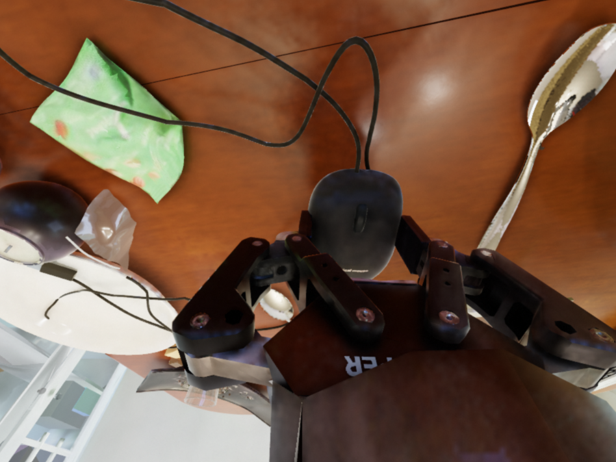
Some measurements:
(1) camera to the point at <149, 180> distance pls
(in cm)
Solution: 21.3cm
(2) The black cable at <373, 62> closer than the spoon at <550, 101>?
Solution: yep
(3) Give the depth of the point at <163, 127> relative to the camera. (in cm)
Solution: 18.5cm
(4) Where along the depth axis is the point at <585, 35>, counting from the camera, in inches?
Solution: 5.5in
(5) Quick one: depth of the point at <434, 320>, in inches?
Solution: 2.9in
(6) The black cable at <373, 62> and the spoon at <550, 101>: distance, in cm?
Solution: 15.8cm
